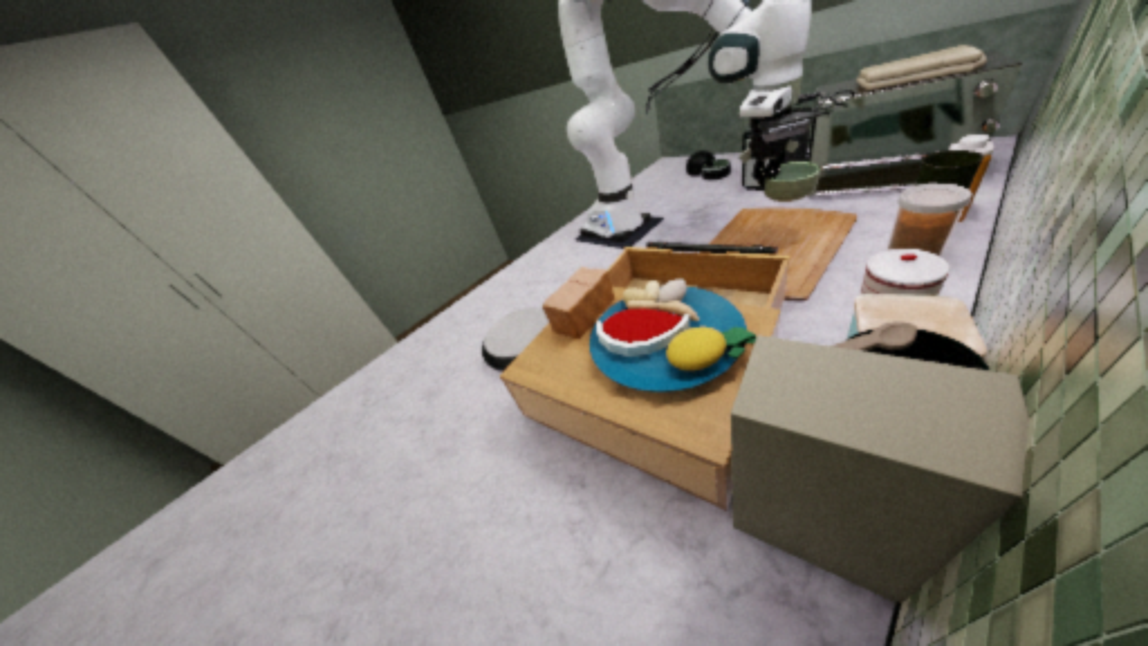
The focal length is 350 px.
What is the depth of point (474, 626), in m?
0.467
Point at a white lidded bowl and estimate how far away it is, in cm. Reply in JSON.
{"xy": [924, 268], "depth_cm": 59.7}
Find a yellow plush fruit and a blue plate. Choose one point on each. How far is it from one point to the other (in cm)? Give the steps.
Yellow plush fruit: at (687, 348), depth ≈ 50.3 cm
Blue plate: at (662, 375), depth ≈ 52.8 cm
Gap across the image ≈ 5.2 cm
Depth gap = 52.8 - 50.3 = 2.5 cm
Straight-line distance = sqrt(gap across the image^2 + depth gap^2) = sqrt(5.2^2 + 2.5^2) = 5.8 cm
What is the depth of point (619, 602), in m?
0.444
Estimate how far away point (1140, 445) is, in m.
0.142
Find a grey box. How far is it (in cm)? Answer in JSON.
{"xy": [812, 427], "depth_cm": 28.6}
